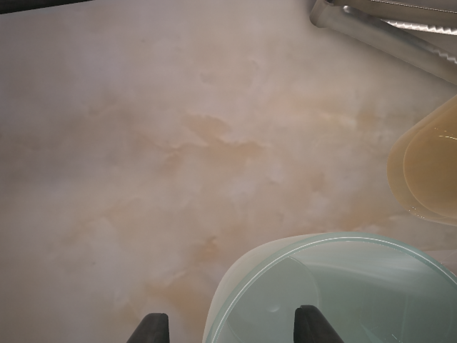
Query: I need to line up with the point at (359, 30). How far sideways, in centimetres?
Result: Right by 8.0 centimetres.
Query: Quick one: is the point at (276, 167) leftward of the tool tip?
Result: No.
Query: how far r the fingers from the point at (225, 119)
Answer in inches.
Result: Around 5.5 inches.
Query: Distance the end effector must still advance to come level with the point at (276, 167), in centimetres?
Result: Around 12.3 centimetres.
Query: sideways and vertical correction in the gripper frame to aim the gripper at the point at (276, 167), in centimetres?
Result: Right by 3.0 centimetres / down by 1.6 centimetres.
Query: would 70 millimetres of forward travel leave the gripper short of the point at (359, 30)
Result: Yes.
